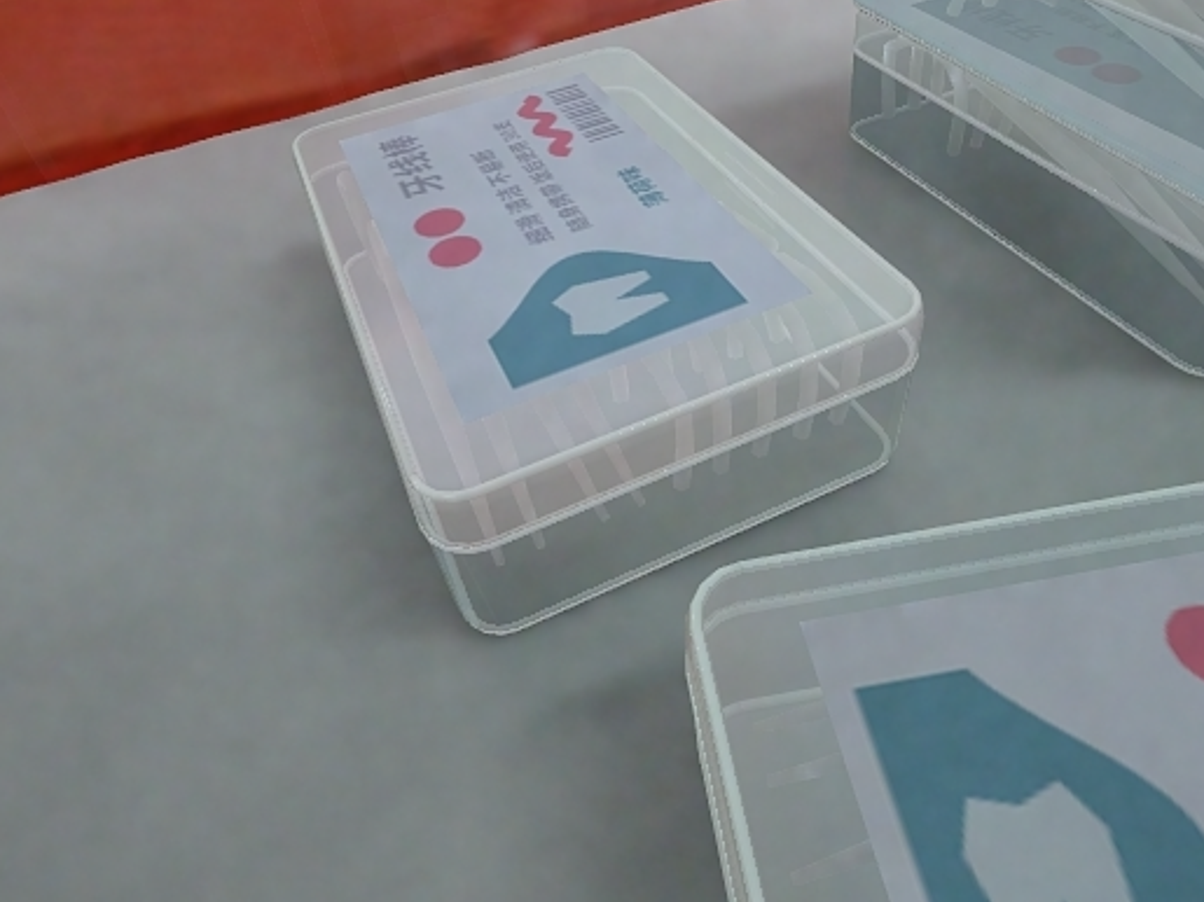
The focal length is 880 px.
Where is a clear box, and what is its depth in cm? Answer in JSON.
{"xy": [711, 342], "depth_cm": 8.9}
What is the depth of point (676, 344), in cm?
8.9
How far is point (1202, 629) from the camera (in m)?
0.063
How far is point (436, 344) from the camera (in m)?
0.093
